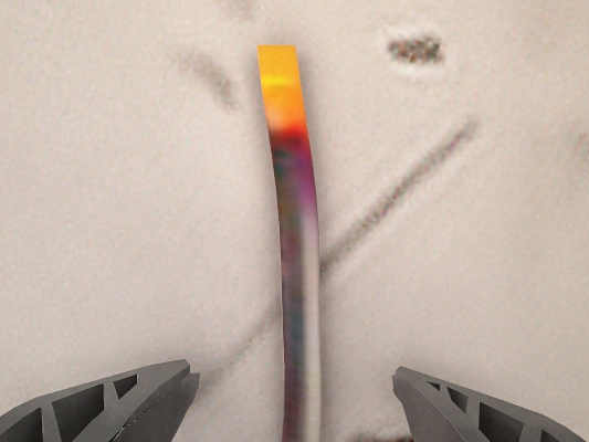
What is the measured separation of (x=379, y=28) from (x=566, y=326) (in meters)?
0.098

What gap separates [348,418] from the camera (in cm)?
13.5

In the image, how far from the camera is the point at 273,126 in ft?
0.377

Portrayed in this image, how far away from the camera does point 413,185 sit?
0.408 feet

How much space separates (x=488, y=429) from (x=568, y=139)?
0.079m

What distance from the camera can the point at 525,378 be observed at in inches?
5.20

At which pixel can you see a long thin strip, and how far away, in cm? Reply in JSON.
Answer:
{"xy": [296, 144], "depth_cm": 11.5}

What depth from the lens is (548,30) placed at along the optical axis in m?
0.117

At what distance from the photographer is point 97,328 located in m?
0.133

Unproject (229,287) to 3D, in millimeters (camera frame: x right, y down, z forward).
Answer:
(-18, 19, 130)

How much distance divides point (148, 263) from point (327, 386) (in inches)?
2.45

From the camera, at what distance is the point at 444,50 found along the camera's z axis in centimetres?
11.9

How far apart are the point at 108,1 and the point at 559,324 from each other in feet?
0.494

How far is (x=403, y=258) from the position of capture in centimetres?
12.8

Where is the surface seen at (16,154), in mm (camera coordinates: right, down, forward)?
(-74, -18, 126)
